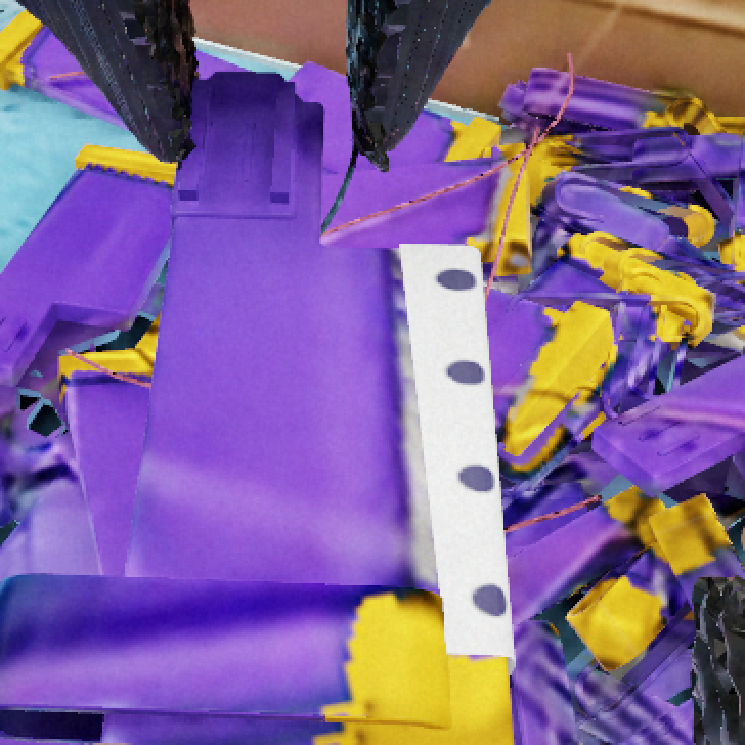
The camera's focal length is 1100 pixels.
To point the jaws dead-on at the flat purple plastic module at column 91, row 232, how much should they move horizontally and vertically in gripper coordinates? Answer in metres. Left by 0.053 metres, down by 0.035 metres.
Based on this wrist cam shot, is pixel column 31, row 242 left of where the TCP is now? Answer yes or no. Yes.
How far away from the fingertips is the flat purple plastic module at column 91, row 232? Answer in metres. 0.179 metres.
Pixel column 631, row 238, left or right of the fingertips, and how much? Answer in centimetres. Right by 7.3 centimetres.
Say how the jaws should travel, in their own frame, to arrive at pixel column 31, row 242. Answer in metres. Left by 0.066 metres, down by 0.035 metres, forward by 0.162 metres.
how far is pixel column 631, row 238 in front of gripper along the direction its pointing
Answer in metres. 0.160 metres.
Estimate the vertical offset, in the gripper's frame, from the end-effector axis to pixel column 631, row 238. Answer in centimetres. Down by 3.3 centimetres.
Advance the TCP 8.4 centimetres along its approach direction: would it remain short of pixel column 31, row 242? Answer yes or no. Yes.
